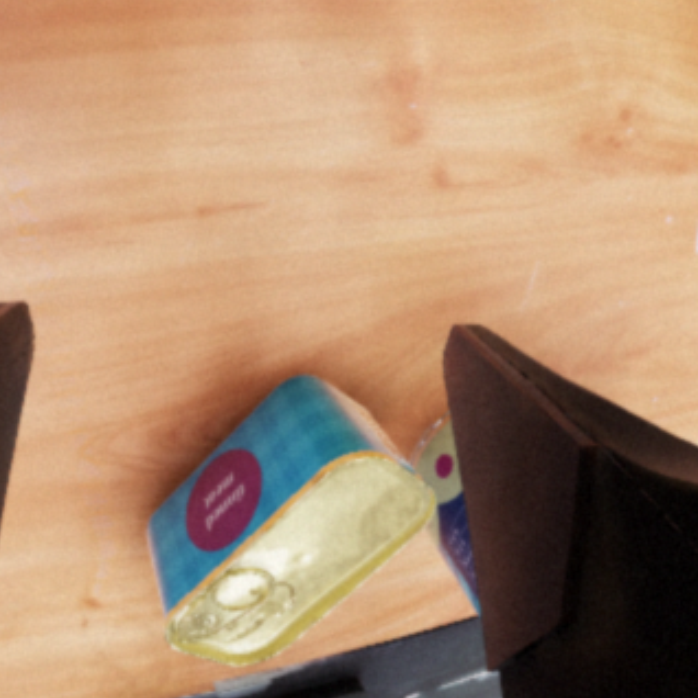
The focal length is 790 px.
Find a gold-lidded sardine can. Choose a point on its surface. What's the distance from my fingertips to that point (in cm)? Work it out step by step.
Where the fingertips would meet: pixel (240, 307), depth ~ 14.2 cm
Gold-lidded sardine can: pixel (242, 508), depth ~ 24.5 cm
Forward = object depth - fingertip depth = 24.5 - 14.2 = 10.3 cm
Right of the fingertips ~ 0.0 cm
Down from the fingertips ~ 5.7 cm
Straight-line distance = sqrt(forward**2 + right**2 + down**2) = sqrt(10.3**2 + 0.0**2 + 5.7**2) = 11.8 cm
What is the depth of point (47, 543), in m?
0.28
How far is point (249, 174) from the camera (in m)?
0.22
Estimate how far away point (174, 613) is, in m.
0.24
